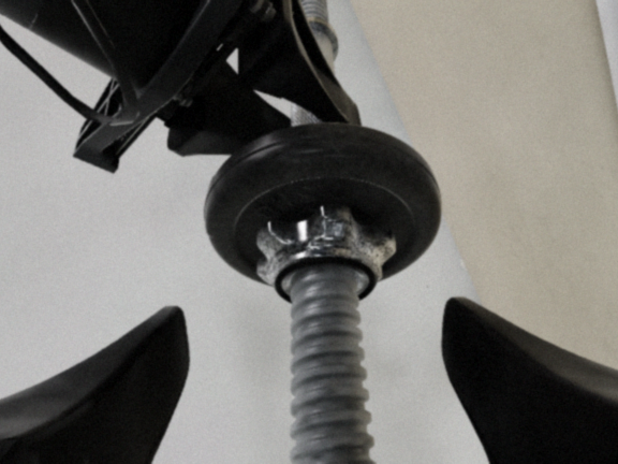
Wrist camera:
Q: Which lies at a shorter distance from the camera: the silver star nut at (x=299, y=244) or pixel (x=479, y=302)?
A: silver star nut at (x=299, y=244)
Q: Using depth, how far is the silver dumbbell bar at (x=333, y=367) from the silver star nut at (x=299, y=244)? [millimeters] Just the number.
A: 41
Q: Along the viewing direction, how far away is the silver dumbbell bar at (x=333, y=367)? [millimeters] Just the number.
A: 115
